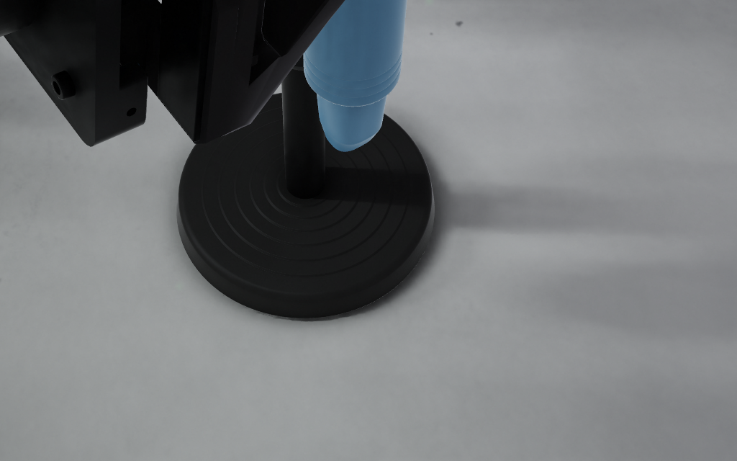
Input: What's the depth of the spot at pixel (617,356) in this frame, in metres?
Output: Around 0.58 meters.
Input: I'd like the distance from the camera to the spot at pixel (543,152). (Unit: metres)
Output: Somewhere near 0.63 meters.
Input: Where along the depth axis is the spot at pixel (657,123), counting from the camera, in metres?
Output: That's 0.64 meters.
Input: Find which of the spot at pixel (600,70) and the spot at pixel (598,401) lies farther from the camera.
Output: Farther: the spot at pixel (600,70)
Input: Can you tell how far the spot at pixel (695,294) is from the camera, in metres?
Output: Its depth is about 0.59 meters.
